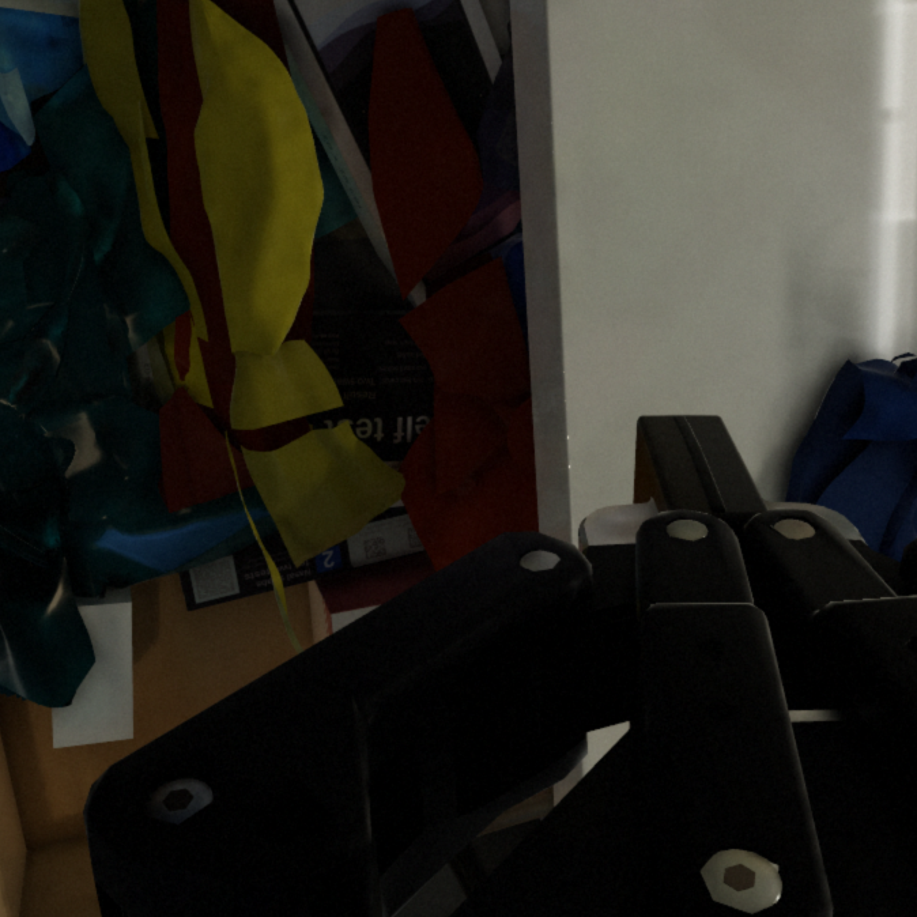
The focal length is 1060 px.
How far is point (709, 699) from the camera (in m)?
0.091
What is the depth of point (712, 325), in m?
0.460
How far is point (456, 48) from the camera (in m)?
0.519
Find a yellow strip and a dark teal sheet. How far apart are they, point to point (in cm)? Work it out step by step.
Yellow strip: at (260, 263), depth ≈ 43.4 cm
Dark teal sheet: at (38, 299), depth ≈ 47.0 cm
Difference in the image plane ≈ 10.8 cm
Depth difference = 47.0 - 43.4 = 3.6 cm
Total distance = sqrt(difference in the image plane^2 + depth difference^2) = sqrt(10.8^2 + 3.6^2) = 11.4 cm
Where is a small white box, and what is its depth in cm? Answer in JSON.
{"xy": [104, 712], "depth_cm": 52.4}
